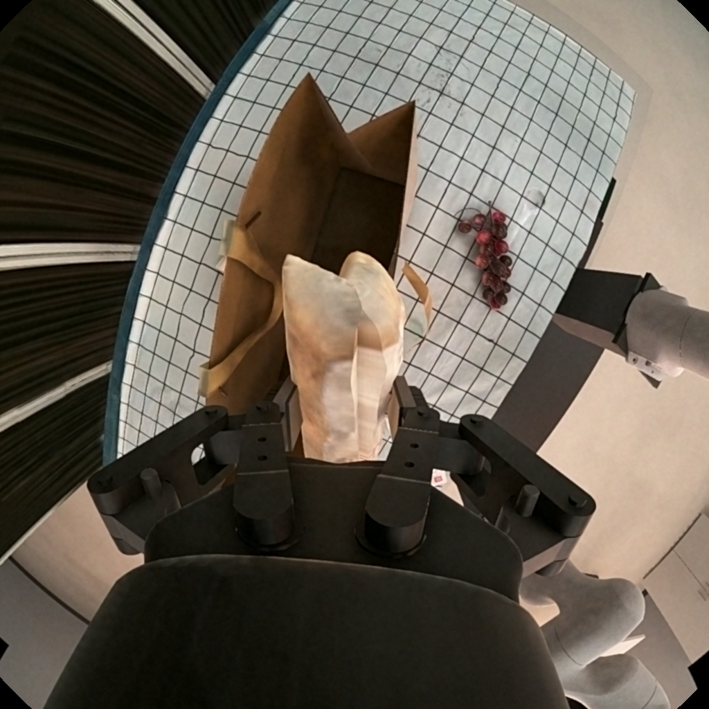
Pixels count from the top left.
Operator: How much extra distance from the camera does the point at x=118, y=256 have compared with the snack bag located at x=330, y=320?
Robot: 59.0 cm
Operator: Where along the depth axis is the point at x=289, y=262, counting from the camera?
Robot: 12.4 cm
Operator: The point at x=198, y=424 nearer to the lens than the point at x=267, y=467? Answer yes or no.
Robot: no
